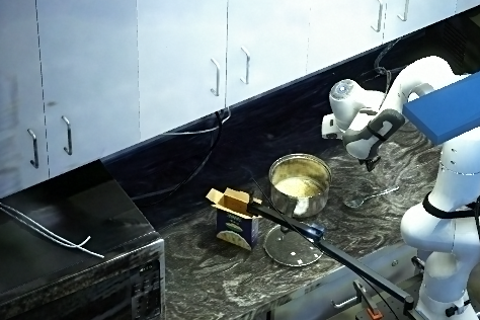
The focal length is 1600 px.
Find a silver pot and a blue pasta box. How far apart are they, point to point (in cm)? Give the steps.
Silver pot: pixel (294, 162), depth ≈ 449.1 cm
Blue pasta box: pixel (228, 214), depth ≈ 427.7 cm
Offset in the image plane ≈ 21.7 cm
Depth offset = 449.1 - 427.7 = 21.4 cm
Straight-line distance = √(offset in the image plane² + depth offset²) = √(21.7² + 21.4²) = 30.5 cm
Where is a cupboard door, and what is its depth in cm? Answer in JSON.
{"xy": [192, 80], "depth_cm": 393.7}
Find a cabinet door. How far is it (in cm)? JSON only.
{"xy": [96, 105], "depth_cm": 378.8}
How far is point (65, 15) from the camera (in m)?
3.562
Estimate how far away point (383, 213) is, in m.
4.467
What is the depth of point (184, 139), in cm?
453.1
